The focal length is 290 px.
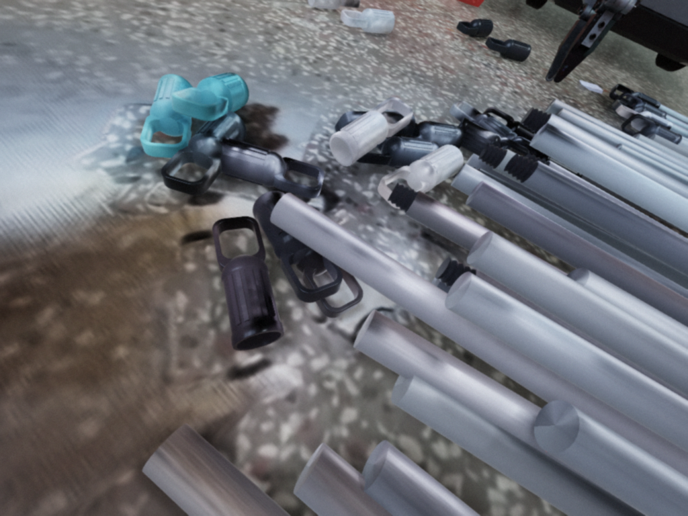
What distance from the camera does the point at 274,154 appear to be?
0.217 metres

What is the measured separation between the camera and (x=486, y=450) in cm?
12.4

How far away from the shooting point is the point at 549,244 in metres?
0.214

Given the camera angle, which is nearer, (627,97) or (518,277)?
(518,277)

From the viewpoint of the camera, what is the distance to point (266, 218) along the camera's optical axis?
0.607 ft

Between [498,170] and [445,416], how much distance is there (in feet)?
0.764

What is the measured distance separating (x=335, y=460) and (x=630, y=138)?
1.932 feet

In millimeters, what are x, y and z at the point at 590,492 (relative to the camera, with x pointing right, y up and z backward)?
(105, -100, -123)

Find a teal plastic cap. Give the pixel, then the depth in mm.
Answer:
(210,96), 214 mm

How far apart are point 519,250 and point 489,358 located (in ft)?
0.194

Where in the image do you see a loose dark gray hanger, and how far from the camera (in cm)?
(206, 154), 20.3 cm

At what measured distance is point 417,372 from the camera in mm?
129

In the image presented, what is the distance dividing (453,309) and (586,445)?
0.210 feet

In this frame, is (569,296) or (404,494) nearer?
(404,494)

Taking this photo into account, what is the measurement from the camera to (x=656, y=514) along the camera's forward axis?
0.103 metres

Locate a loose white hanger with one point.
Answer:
(432, 170)

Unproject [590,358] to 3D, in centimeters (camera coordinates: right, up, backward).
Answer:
(10.9, -4.4, -12.8)

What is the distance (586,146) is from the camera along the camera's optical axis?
9.64 inches

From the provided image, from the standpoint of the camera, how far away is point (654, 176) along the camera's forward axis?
0.254 metres

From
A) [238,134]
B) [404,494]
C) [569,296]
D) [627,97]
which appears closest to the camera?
[404,494]
